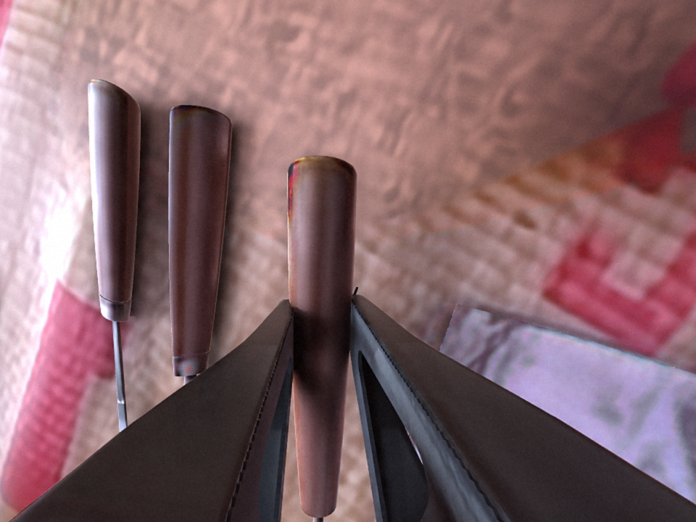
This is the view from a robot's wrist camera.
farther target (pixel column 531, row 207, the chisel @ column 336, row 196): pixel column 531, row 207
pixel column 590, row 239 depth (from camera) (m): 0.112
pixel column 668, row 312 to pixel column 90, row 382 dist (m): 0.244
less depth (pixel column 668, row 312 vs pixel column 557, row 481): pixel column 557, row 481
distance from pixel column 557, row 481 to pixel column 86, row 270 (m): 0.167
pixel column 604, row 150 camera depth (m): 0.109
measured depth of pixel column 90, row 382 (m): 0.126
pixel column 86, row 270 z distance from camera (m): 0.114
